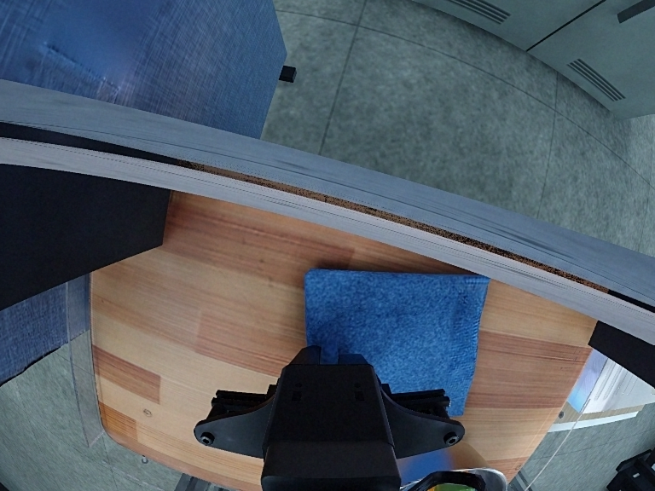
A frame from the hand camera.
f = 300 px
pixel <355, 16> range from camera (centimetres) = 60.1
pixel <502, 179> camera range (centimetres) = 66.4
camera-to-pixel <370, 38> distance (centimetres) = 61.1
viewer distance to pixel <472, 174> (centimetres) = 66.3
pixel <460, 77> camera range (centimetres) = 62.5
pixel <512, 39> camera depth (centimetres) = 54.7
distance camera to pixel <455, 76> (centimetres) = 62.5
